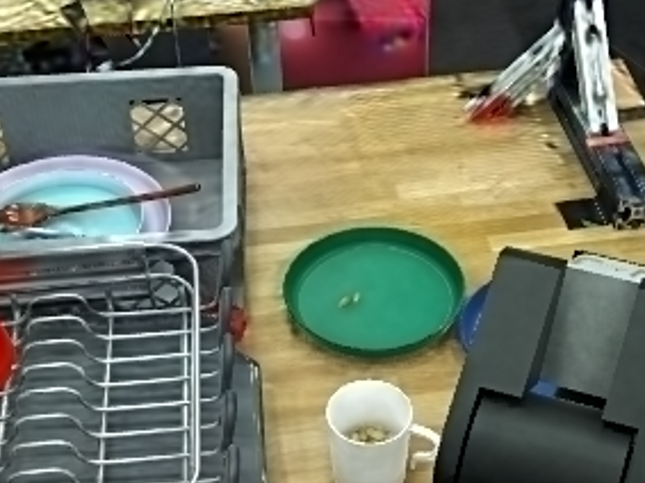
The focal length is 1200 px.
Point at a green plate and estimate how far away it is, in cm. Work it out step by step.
Position in the image: (406, 301)
Edges: (283, 291), (464, 291)
Span in the image = 464 − 283 = 181 px
Actual span ≈ 18.5 cm
Depth = focal length × actual span / span in the image = 1200 × 18.5 / 181 = 122.7 cm
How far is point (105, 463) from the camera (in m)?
1.029
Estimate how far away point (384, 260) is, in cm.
127.3
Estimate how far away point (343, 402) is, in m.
1.048
